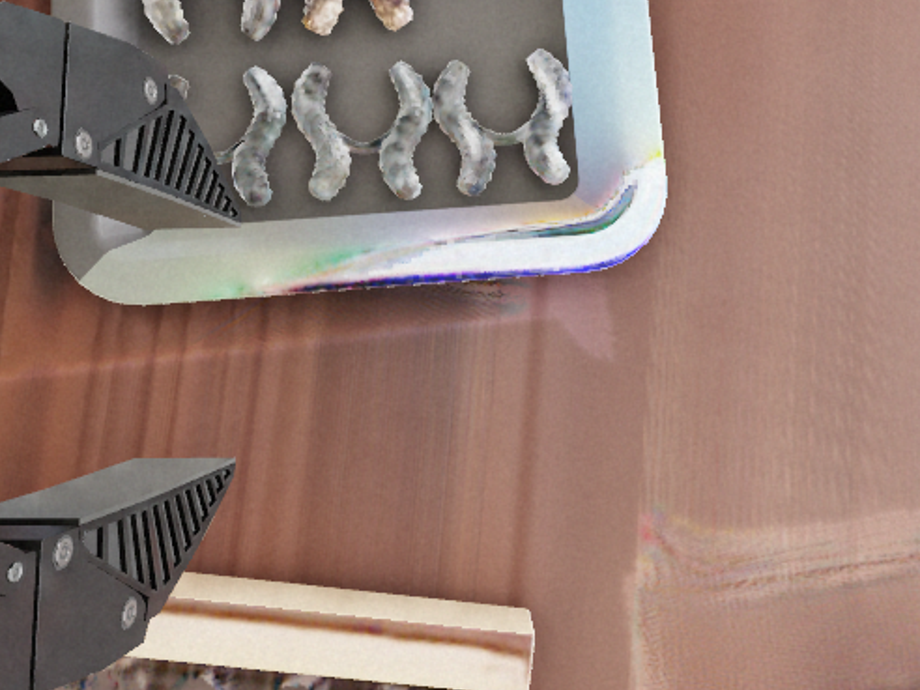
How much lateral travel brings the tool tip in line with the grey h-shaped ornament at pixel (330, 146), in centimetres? 2.1 cm to the right.
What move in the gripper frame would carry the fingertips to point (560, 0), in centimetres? 10.2 cm to the right; 12.4 cm up; 6.3 cm forward.
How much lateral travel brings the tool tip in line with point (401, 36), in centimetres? 4.4 cm to the right.
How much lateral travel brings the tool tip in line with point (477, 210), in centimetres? 7.2 cm to the right.
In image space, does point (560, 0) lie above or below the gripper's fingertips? Above.
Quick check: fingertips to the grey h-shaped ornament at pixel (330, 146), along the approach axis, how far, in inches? 1.9 in.
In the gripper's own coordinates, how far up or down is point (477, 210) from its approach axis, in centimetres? 4.6 cm up.
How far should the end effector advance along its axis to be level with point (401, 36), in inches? 2.3 in.
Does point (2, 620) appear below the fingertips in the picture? Yes.
